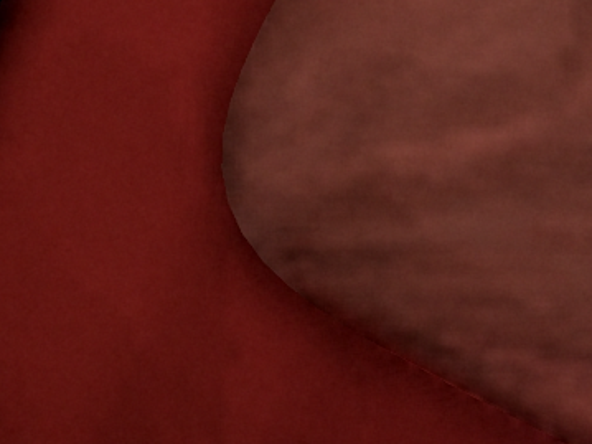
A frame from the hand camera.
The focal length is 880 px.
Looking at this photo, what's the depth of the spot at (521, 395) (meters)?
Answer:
0.096 meters
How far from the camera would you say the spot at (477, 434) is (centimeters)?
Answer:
15.0 centimeters
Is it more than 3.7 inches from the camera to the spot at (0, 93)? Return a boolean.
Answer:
true
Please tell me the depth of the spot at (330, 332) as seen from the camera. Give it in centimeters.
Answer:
15.3 centimeters
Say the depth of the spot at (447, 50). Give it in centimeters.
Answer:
6.6 centimeters
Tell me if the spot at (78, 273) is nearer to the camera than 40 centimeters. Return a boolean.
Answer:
true
